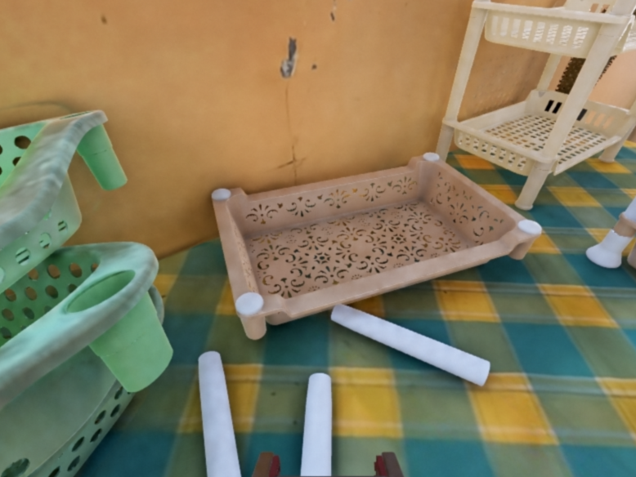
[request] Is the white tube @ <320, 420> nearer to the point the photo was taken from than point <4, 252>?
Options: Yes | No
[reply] No
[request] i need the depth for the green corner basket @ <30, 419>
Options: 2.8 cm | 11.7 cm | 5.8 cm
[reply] 11.7 cm
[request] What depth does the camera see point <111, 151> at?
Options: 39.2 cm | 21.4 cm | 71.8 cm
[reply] 21.4 cm
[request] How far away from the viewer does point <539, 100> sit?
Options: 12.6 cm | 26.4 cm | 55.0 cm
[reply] 55.0 cm
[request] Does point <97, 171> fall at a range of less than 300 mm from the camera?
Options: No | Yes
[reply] Yes
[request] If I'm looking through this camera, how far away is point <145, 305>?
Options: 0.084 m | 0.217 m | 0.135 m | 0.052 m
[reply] 0.135 m
